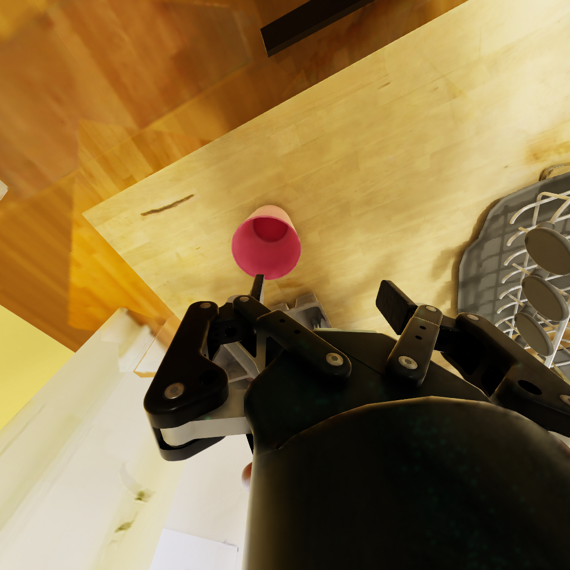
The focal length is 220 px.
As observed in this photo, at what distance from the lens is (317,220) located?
11.98 inches

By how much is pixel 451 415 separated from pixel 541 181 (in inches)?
15.42

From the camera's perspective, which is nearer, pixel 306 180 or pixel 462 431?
pixel 462 431

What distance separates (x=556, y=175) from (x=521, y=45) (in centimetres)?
15.7

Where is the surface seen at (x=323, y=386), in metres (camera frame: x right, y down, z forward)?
(0.013, 0.033, 0.072)

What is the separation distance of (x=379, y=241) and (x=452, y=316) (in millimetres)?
225

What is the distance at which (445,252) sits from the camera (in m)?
0.331

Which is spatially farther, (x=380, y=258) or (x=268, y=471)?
(x=380, y=258)

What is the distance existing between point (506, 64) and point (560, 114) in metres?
0.090

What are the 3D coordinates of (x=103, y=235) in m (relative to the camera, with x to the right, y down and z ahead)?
(-0.264, -0.072, 0.317)

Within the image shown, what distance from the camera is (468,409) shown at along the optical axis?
38 mm

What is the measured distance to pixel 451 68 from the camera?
218mm

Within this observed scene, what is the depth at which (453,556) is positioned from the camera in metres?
0.024

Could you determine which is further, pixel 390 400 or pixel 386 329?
pixel 386 329

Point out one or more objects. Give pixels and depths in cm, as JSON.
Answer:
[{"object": "pink cup", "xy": [253, 241], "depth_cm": 29.9}]

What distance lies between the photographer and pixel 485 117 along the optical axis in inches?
9.45

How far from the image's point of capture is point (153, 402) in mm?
61

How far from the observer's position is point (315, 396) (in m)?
0.068
